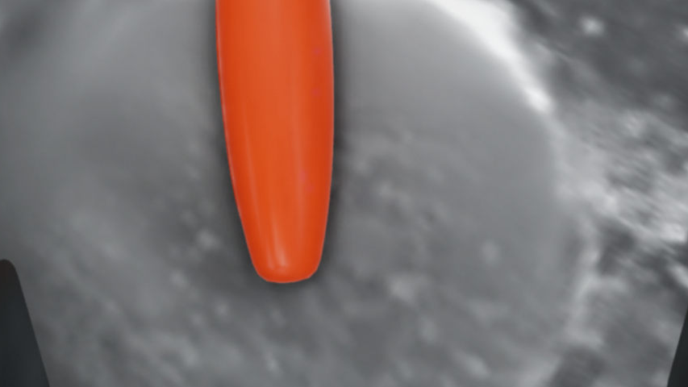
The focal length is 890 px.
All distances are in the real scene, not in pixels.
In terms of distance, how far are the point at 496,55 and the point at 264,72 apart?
45 millimetres

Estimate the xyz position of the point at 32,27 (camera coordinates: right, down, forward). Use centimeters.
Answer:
(-5.6, -3.0, 16.2)

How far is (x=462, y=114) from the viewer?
0.161 meters

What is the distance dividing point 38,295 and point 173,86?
4.5 cm

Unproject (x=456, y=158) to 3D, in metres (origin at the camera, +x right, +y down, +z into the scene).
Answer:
(0.020, -0.006, 0.161)

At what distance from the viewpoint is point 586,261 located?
0.161 meters

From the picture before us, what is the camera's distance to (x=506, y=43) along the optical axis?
0.160m

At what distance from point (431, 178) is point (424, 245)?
12mm

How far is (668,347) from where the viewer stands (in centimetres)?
16.1

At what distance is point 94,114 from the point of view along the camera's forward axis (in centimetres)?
16.2

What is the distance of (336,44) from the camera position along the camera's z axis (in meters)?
0.161

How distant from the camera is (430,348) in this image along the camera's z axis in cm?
16.1

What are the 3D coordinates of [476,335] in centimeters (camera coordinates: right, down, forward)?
(2.4, 2.6, 16.1)

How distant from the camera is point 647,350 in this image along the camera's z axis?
0.161 metres

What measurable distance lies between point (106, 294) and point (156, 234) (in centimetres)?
1.4

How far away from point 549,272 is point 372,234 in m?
0.033

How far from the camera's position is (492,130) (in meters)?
0.161
